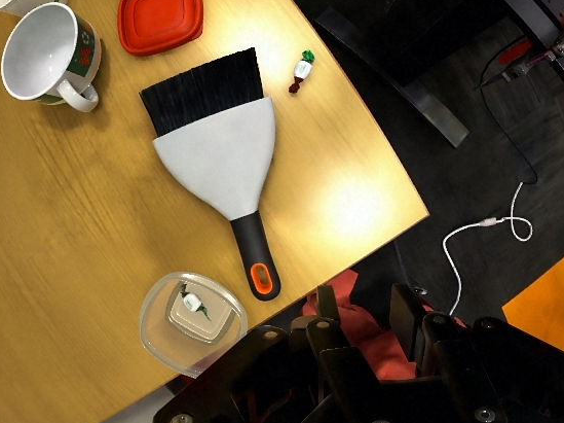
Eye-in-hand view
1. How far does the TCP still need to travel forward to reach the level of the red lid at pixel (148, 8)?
Ignoring sideways offset, the red lid at pixel (148, 8) is ahead of the fingertips along the gripper's pointing direction by 27.5 centimetres.
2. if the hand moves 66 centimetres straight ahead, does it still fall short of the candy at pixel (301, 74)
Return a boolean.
false
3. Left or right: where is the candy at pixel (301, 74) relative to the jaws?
To reach the candy at pixel (301, 74), the hand has to go left.
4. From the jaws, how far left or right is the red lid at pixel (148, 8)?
The lateral shift required before the jaws line up with the red lid at pixel (148, 8) is 22.0 centimetres left.
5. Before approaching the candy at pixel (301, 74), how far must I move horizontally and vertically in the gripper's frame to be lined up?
In gripper coordinates, pointing the fingers straight at the candy at pixel (301, 74) calls for a shift of 2.5 centimetres left and 15.7 centimetres up.
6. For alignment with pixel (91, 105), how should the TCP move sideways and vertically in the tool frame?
The in-plane displacement between the gripper axis and pixel (91, 105) amounts to 26.8 centimetres left and 13.7 centimetres up.
